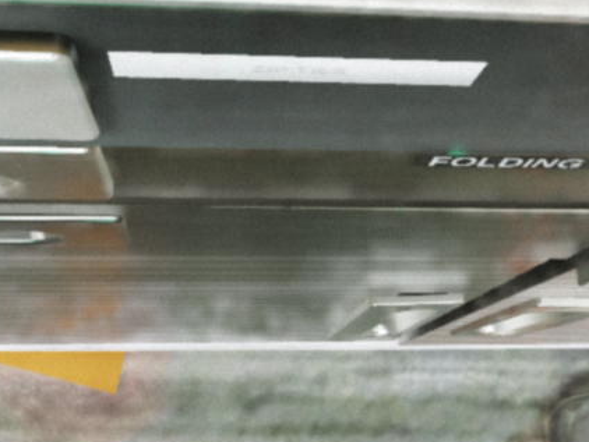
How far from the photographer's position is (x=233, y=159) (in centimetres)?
28.1

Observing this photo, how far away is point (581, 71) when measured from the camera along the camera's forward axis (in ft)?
0.609

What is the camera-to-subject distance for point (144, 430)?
3.220ft

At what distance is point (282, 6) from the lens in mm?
157

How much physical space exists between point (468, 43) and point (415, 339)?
0.629 m

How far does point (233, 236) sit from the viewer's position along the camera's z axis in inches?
14.86

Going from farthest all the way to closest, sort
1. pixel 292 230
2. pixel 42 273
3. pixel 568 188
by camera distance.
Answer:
pixel 42 273 → pixel 292 230 → pixel 568 188

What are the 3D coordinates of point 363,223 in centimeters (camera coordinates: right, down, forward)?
(2.5, 0.1, 35.7)

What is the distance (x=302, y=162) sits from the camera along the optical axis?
0.284 metres

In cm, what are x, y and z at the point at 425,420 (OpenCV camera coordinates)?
(13.3, 20.3, 100.6)

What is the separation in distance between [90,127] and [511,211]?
17.9 centimetres

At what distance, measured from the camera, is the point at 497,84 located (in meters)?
0.193

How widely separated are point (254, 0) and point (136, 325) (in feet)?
1.808

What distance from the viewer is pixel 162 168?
11.42 inches

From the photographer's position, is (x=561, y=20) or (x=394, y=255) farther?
(x=394, y=255)

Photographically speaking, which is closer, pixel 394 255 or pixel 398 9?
pixel 398 9

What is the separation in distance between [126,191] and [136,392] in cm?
70.0

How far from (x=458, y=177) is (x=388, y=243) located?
0.092 meters

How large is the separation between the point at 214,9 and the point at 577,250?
0.285 m

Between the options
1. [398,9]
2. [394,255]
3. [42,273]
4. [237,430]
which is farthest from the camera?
[237,430]

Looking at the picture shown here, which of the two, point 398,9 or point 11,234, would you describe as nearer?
point 398,9

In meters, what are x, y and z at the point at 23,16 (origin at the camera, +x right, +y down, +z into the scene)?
(-0.043, -0.032, 0.160)

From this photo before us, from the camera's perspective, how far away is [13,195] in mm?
299
